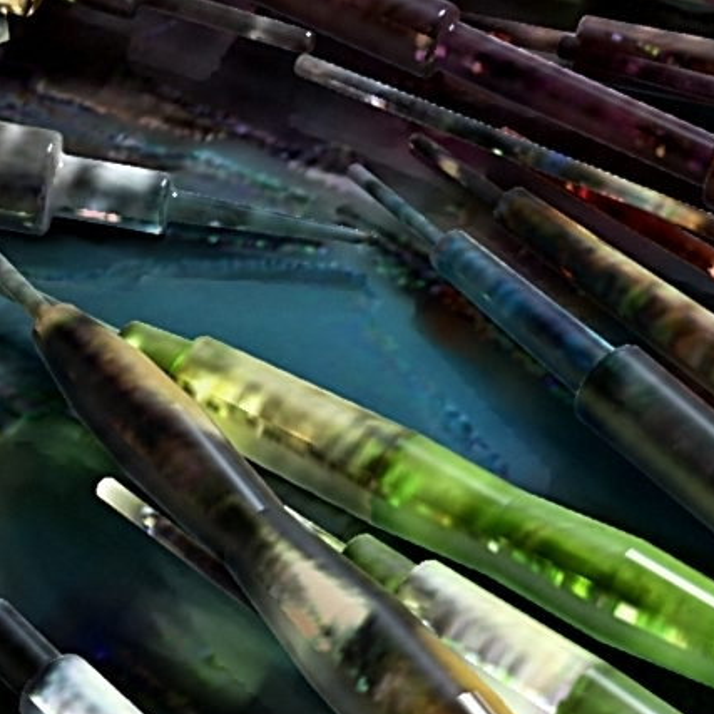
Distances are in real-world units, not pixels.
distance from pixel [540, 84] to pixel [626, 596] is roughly 6.1 centimeters
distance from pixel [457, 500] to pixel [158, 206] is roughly 4.6 centimeters
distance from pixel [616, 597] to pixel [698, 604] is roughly 0.7 centimeters
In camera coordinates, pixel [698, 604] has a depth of 58.7 centimeters.
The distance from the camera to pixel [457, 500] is 59.5 centimeters.
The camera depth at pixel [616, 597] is 58.8 centimeters.
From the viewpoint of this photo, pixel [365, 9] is 63.1 centimeters away.
